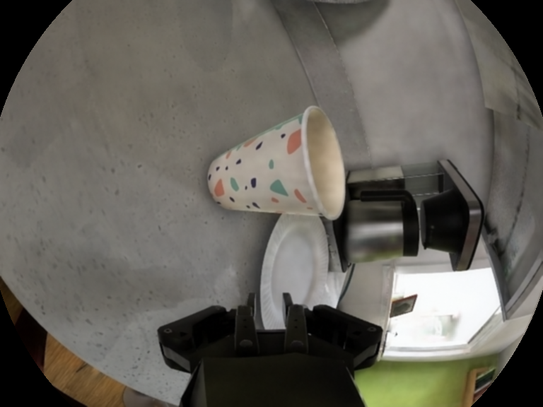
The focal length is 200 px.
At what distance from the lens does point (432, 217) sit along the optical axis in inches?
11.64

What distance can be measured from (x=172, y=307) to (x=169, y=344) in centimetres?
6.4

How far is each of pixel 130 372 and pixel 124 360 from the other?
0.049ft

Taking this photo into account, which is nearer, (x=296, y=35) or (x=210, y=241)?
(x=210, y=241)

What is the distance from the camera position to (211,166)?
18.2 centimetres

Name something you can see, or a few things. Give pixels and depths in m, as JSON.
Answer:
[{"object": "coffee filter basket", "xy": [445, 234], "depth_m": 0.273}, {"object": "white speckled paper cup", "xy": [305, 180], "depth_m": 0.115}, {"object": "steel coffee carafe", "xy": [386, 234], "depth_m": 0.345}]

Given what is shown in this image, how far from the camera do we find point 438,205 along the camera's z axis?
0.293 metres

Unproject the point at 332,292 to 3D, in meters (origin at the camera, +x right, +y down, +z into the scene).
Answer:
(0.162, 0.237, 0.466)

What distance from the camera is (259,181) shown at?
13.9 cm

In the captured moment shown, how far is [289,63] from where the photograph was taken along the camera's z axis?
1.203 ft

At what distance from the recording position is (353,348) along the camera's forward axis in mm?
81

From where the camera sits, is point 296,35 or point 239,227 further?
point 296,35

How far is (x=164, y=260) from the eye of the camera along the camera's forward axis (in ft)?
0.453

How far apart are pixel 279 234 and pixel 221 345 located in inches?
6.92

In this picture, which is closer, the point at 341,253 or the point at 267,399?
the point at 267,399

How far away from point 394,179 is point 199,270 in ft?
1.496

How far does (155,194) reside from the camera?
0.137 meters

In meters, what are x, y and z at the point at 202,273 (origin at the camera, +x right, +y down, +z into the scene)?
(-0.064, 0.065, 0.167)
